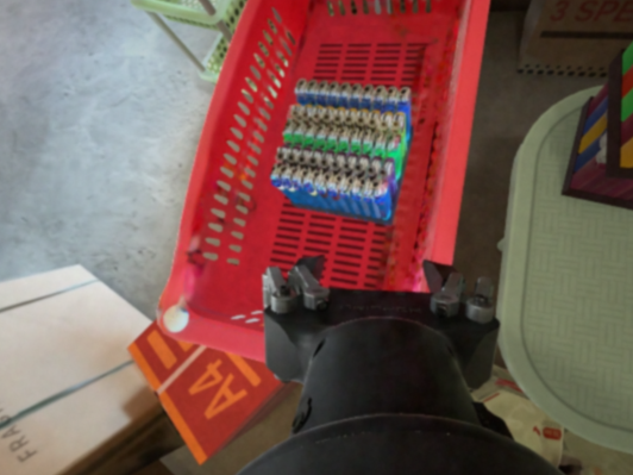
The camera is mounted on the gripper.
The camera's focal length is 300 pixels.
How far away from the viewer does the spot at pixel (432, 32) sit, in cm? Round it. about 40 centimetres
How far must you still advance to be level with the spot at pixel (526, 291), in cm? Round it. about 11 centimetres
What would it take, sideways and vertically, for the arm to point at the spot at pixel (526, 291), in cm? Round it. 19 centimetres right; 7 centimetres down
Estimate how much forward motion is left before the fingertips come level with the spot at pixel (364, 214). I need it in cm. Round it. about 12 centimetres
